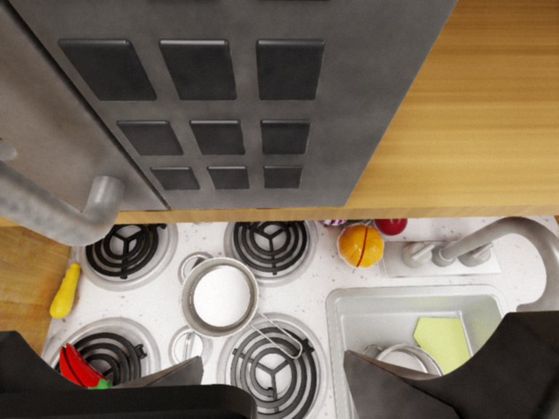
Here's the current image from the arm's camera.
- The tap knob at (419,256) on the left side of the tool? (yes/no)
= no
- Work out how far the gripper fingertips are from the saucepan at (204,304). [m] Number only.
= 0.247
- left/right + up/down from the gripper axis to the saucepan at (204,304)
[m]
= 0.090 left, then 0.129 down
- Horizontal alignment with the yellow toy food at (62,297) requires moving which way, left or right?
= left
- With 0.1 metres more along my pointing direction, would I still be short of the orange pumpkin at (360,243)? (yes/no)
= yes
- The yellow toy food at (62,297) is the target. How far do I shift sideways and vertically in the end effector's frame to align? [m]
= 0.271 left, then 0.113 down
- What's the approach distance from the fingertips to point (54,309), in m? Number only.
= 0.180
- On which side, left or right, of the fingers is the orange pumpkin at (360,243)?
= right
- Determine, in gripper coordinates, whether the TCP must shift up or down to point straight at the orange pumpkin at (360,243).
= down
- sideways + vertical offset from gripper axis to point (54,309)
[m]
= 0.274 left, then 0.122 down
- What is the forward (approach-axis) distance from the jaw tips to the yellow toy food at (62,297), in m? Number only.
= 0.193
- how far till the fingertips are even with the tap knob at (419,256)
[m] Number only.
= 0.198
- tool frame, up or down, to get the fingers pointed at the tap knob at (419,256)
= down
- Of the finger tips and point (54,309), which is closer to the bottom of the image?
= the finger tips
